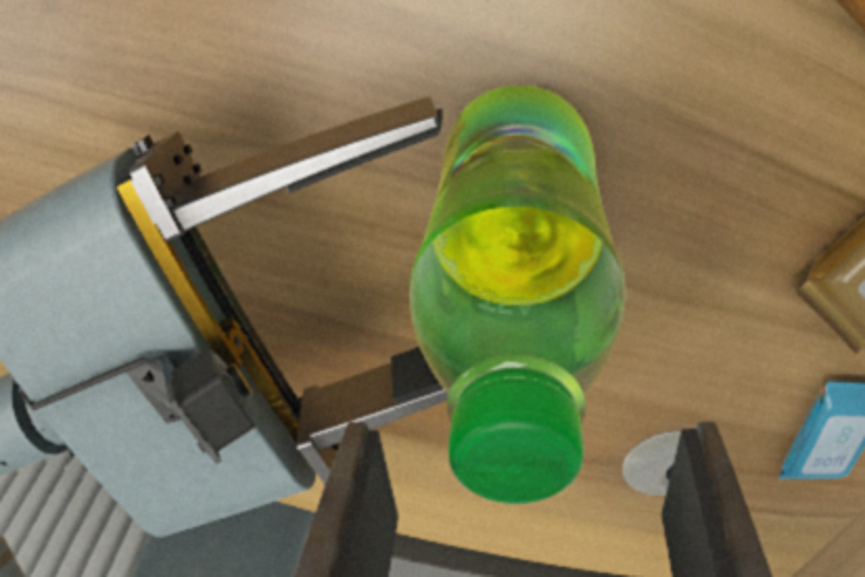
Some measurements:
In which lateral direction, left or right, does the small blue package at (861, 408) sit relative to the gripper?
right
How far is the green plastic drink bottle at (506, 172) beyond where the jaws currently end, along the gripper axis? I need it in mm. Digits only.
90
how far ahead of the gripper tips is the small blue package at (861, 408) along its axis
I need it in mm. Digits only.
184
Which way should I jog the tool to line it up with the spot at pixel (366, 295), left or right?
left
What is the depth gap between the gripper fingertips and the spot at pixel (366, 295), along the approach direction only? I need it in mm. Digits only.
203
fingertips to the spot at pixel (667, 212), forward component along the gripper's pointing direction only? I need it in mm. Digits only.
204
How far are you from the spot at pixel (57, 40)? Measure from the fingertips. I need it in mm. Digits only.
332
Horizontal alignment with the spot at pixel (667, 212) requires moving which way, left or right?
right
